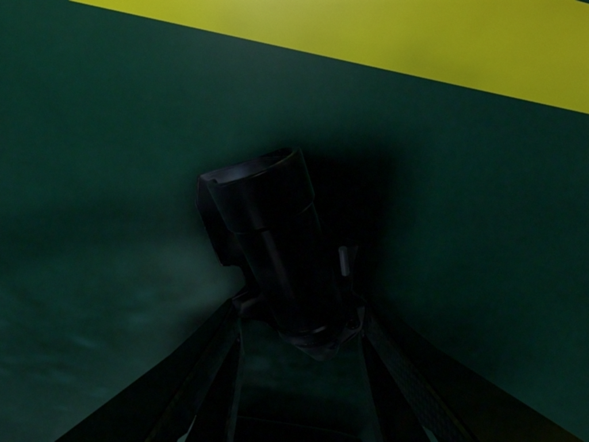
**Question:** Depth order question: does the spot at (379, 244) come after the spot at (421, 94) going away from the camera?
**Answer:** yes

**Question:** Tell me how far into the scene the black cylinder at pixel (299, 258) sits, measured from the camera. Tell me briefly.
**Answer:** Roughly 0.070 meters from the viewpoint.

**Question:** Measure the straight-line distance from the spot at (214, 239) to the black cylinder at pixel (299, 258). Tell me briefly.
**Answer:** 0.026 meters

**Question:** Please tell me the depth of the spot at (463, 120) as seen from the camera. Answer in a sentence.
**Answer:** I'd say 0.070 meters.

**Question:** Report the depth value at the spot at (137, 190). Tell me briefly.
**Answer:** About 0.077 meters.

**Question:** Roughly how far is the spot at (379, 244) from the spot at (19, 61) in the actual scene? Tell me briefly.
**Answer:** Somewhere around 0.105 meters.

